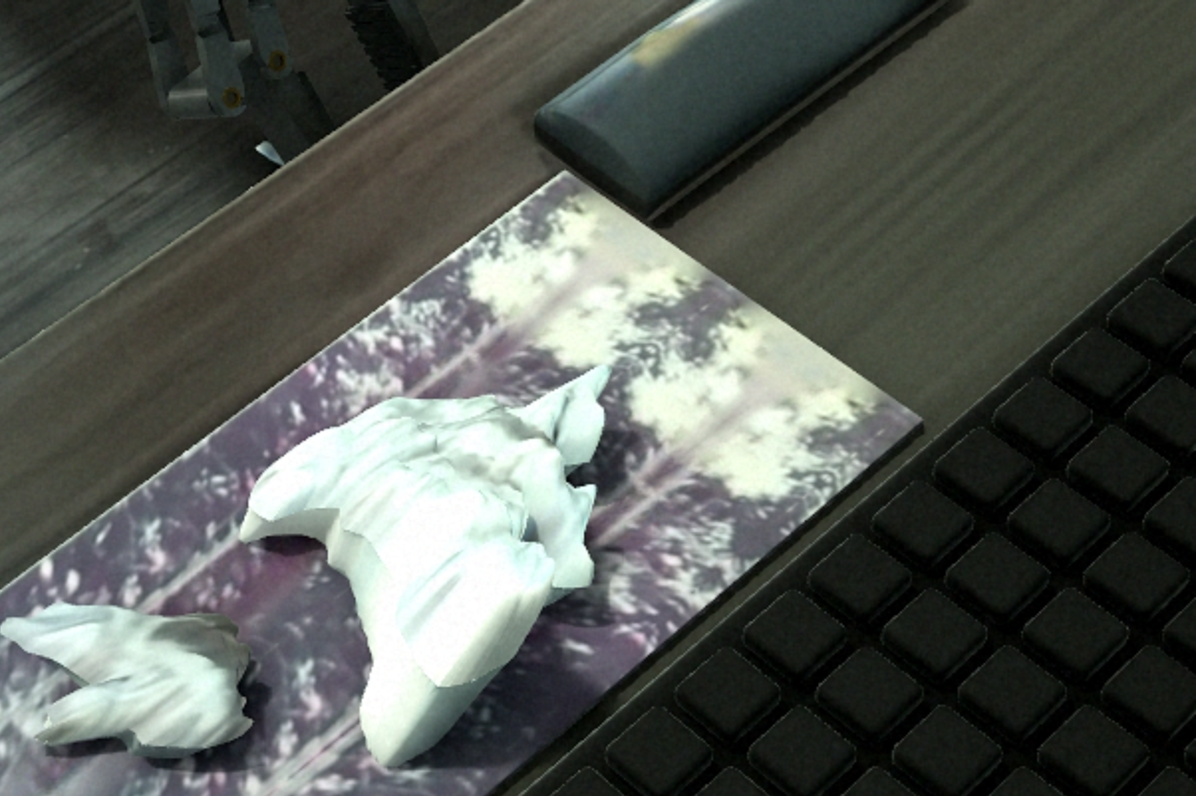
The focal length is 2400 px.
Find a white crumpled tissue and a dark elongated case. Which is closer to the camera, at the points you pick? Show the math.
White crumpled tissue: pixel (177, 693), depth ≈ 52.5 cm
Dark elongated case: pixel (694, 94), depth ≈ 62.5 cm
Depths: 52.5 < 62.5
Answer: white crumpled tissue
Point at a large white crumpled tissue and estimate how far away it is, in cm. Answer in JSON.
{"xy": [420, 503], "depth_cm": 54.2}
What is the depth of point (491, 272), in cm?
61.3
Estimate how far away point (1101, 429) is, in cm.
55.1
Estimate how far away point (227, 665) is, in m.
0.526
